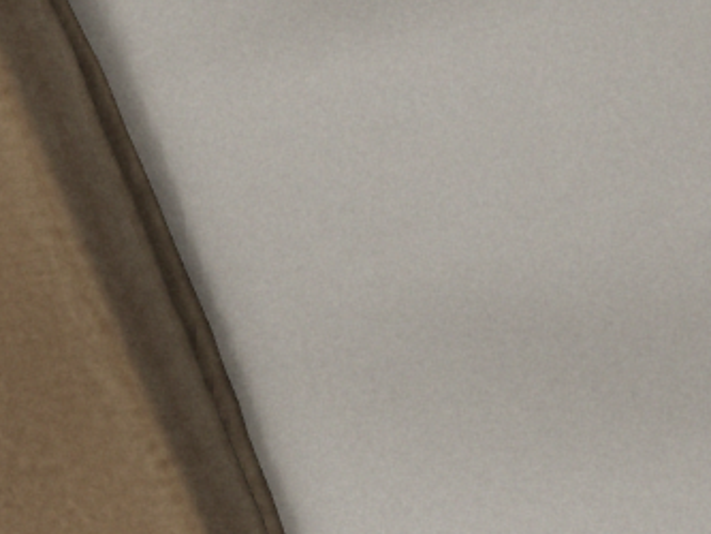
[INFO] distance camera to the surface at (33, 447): 27.4 cm
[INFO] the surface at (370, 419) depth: 26.3 cm
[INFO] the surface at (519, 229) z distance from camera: 24.4 cm
